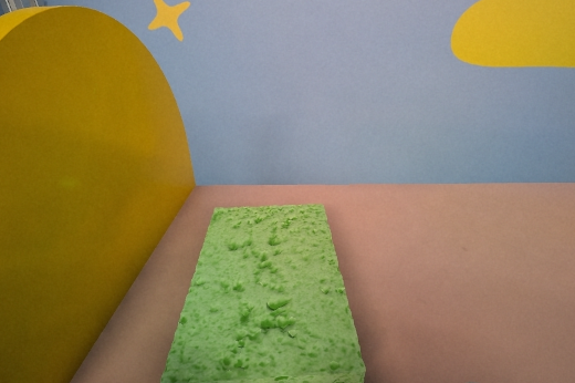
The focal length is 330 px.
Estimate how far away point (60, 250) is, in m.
0.126
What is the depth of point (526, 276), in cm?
18.0
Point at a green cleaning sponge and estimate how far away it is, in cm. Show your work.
Location: (299, 323)
Opposite edges: (180, 314), (348, 302)
Span in the image = √((348 − 180)² + (314 − 302)²) = 168 px
Physical span ≈ 6.9 cm
Distance = focal length × physical span / span in the image = 330 × 6.9 / 168 = 13.6 cm
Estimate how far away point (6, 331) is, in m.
0.103
